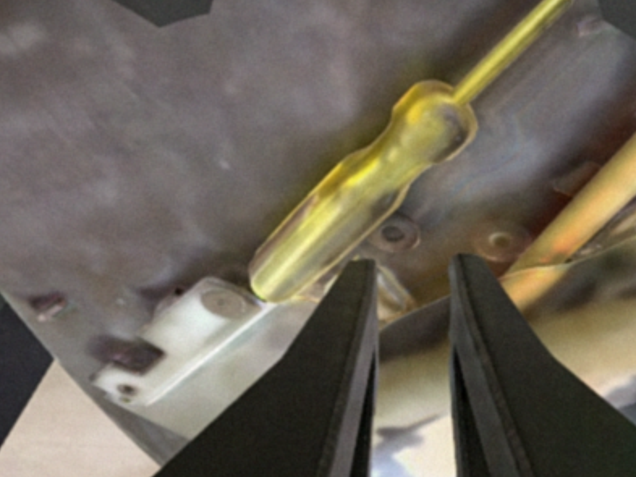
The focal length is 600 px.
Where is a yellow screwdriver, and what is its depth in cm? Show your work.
Location: (339, 212)
Edge pixels: (395, 106), (448, 159)
Apparent span = √((448 - 395)² + (159 - 106)²) = 75 px
Real span ≈ 1.6 cm
Depth = focal length × real span / apparent span = 600 × 1.6 / 75 = 12.8 cm
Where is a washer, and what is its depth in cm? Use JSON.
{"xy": [405, 225], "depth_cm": 15.3}
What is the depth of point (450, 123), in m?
0.120
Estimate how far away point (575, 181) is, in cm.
14.4
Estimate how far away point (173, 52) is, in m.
0.131
